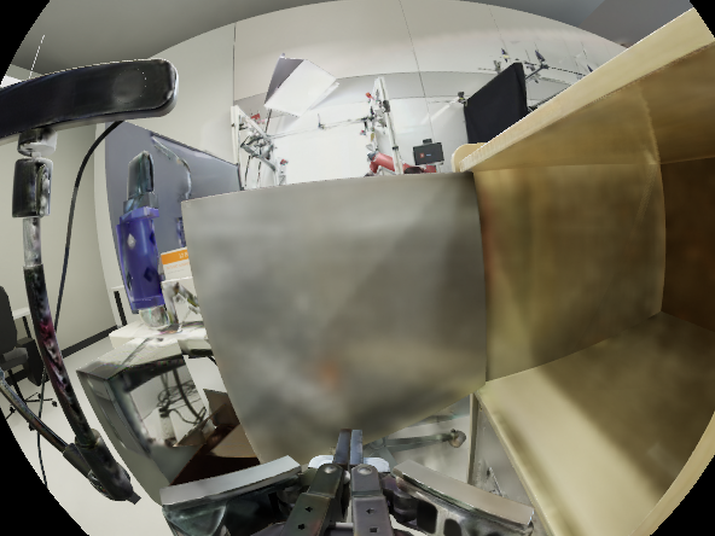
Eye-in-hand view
Report the horizontal and vertical correction that brings the gripper in line with the grey door seen at (376, 277). In millimeters, please. Reply in plain English. Answer: The sideways and vertical offset from the gripper's axis to the grey door seen at (376, 277) is 15mm right and 96mm up.
Report the horizontal and vertical correction that brings the gripper in line with the surface at (503, 237). In millimeters, please. Reply in plain English. Answer: The sideways and vertical offset from the gripper's axis to the surface at (503, 237) is 152mm right and 137mm up.
Report the horizontal and vertical correction that brings the gripper in line with the surface at (232, 314). In millimeters, please. Reply in plain English. Answer: The sideways and vertical offset from the gripper's axis to the surface at (232, 314) is 87mm left and 67mm up.
Report the horizontal and vertical correction that brings the gripper in line with the surface at (245, 272). In millimeters, please. Reply in plain English. Answer: The sideways and vertical offset from the gripper's axis to the surface at (245, 272) is 76mm left and 98mm up.
camera to the grey door seen at (376, 277) distance pls
In millimeters, please. Reply in plain English. Answer: The grey door seen at (376, 277) sits 220mm from the camera.
Please estimate how far the surface at (232, 314) lies ahead of the gripper tips along its pointing axis. In millimeters, please. Reply in plain English. Answer: Looking down the gripper's axis, the fingertips are behind the surface at (232, 314) by 37mm.
What's the range from the camera to the surface at (245, 272) (millimeters)? Reply in plain English. Answer: The estimated depth of the surface at (245, 272) from the camera is 180mm.
What's the approach distance from the fingertips to the surface at (503, 237) (millimeters)? Reply in plain English. Answer: The approach depth from the fingertips to the surface at (503, 237) is about 128mm.
